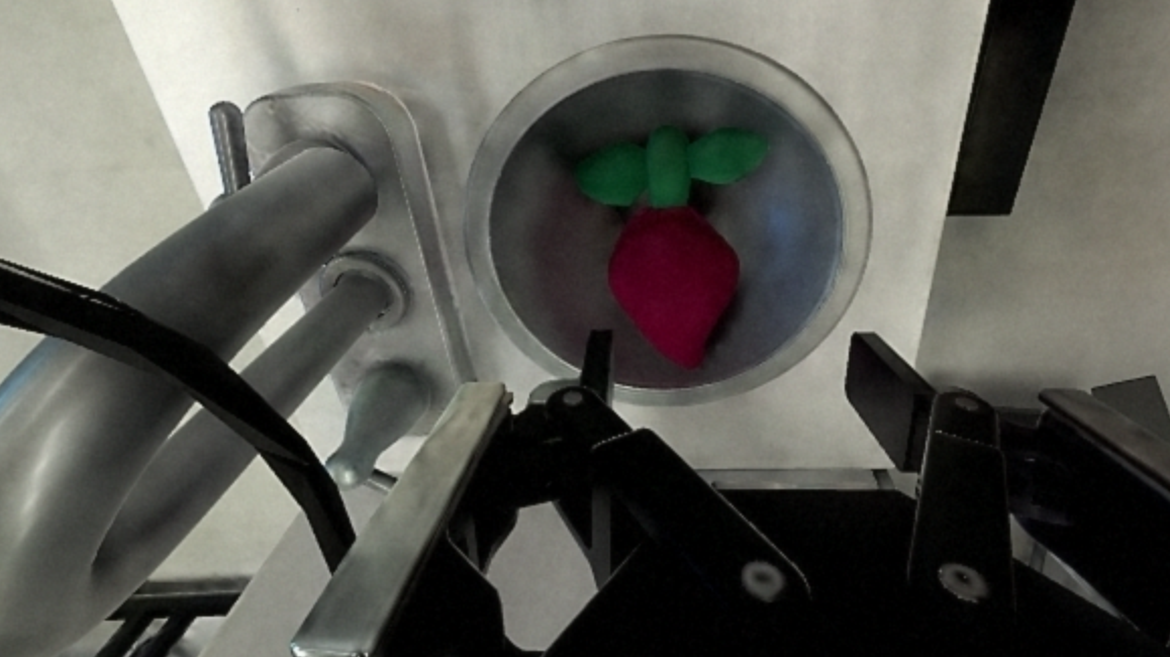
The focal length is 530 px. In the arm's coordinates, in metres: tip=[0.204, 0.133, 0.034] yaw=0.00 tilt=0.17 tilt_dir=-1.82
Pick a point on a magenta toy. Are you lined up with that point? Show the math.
Magenta toy: at (702, 271)
Going straight down, the gripper lands at: (707, 256)
Gap right in the picture ≈ -0.002 m
Gap up in the picture ≈ -0.006 m
Picture right, in the arm's axes = (cos(yaw), sin(yaw)) = (cos(0.00), sin(0.00)) = (1.000, 0.000)
Picture up, in the arm's axes = (-sin(yaw), cos(yaw)) = (0.000, 1.000)
Move = gap right × picture right + gap up × picture up = -0.002 × (1.000, 0.000) + (-0.006) × (0.000, 1.000) = (-0.002, -0.006) m
Goal = tip + move = (0.204, 0.133) + (-0.002, -0.006) = (0.202, 0.127) m
Distance to move = √((-0.002)² + (-0.006)²) = 0.006 m
Lined up (within 0.02 m)? 0.006 < 0.02, so yes
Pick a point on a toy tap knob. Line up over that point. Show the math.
Toy tap knob: at (370, 411)
Going straight down, the gripper lands at: (707, 256)
Gap right in the picture ≈ -0.133 m
Gap up in the picture ≈ -0.046 m
Picture right, in the arm's axes = (cos(yaw), sin(yaw)) = (cos(0.00), sin(0.00)) = (1.000, 0.000)
Picture up, in the arm's axes = (-sin(yaw), cos(yaw)) = (0.000, 1.000)
Move = gap right × picture right + gap up × picture up = -0.133 × (1.000, 0.000) + (-0.046) × (0.000, 1.000) = (-0.133, -0.046) m
Goal = tip + move = (0.204, 0.133) + (-0.133, -0.046) = (0.071, 0.087) m
Distance to move = √((-0.133)² + (-0.046)²) = 0.141 m
Already lined up (within 0.02 m)? 0.141 ≥ 0.02, so no
